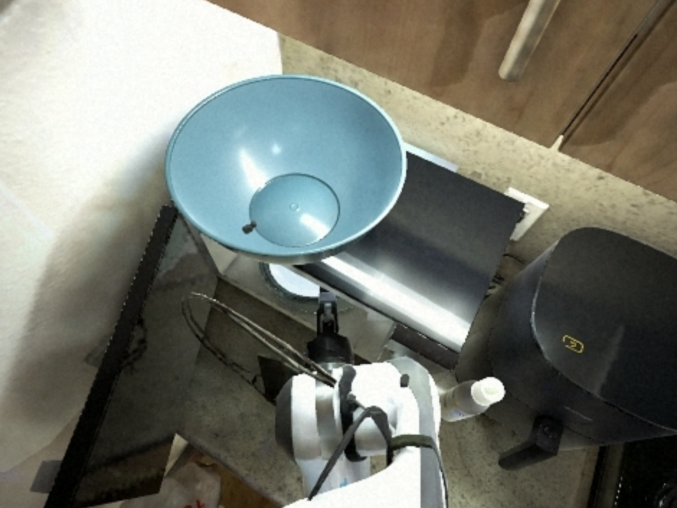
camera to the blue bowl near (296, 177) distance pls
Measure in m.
Around 0.604m.

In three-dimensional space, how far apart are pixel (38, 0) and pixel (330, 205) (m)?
Around 0.380m.

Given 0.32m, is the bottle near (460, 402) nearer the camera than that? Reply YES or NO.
NO.

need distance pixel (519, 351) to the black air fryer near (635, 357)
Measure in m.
Around 0.137m.

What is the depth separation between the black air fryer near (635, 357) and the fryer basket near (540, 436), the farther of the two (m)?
Around 0.072m.

